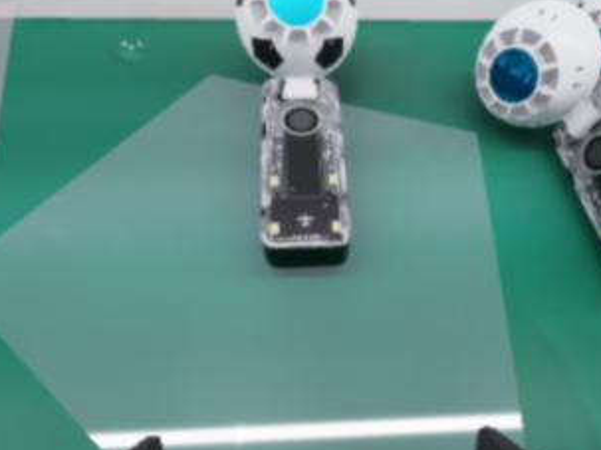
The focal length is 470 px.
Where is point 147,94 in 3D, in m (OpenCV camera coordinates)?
(-0.091, -0.078, 0.303)

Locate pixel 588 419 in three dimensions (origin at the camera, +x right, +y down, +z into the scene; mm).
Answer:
(129, 87, 190)

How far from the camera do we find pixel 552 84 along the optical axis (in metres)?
0.237

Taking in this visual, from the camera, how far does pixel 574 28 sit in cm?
22.9

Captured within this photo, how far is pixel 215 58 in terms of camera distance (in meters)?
0.319

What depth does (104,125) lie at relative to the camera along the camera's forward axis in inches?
11.43

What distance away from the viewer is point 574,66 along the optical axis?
22.9cm

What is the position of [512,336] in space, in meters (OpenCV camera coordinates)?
(0.103, 0.054, 0.212)

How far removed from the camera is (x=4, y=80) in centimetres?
31.2

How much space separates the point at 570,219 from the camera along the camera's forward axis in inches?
9.66

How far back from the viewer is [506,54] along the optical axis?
0.805 ft

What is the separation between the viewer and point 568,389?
0.198m
